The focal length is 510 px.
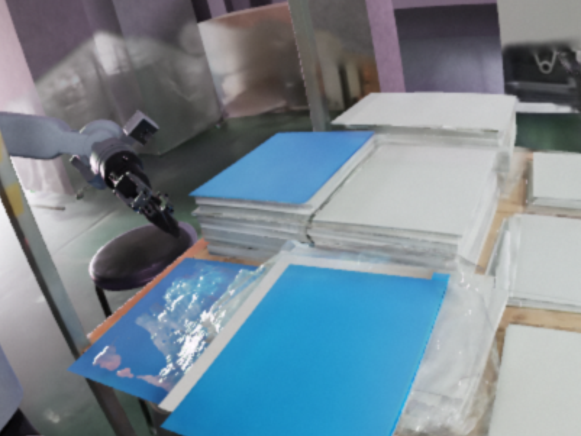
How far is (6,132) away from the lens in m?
0.756

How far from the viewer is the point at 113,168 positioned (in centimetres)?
75.5

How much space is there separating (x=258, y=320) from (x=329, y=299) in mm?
105

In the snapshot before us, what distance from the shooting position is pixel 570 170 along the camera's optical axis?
1042mm

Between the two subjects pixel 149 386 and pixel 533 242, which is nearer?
pixel 149 386

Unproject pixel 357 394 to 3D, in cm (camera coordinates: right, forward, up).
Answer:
(7.8, 54.1, -19.5)

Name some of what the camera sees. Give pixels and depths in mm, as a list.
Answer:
- blue sheet (339,364): 589 mm

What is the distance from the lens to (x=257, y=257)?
956mm

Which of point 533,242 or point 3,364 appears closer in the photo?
point 3,364

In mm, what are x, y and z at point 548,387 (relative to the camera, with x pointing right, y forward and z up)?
(327, 551, -197)

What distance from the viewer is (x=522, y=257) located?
0.802 meters

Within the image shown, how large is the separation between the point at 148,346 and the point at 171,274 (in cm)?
21.8

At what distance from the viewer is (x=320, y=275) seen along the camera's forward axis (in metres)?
0.765

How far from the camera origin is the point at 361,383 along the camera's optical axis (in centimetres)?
55.6

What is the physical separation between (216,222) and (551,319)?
2.049 ft

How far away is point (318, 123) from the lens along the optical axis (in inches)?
59.44

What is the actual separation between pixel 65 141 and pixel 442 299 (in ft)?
2.118
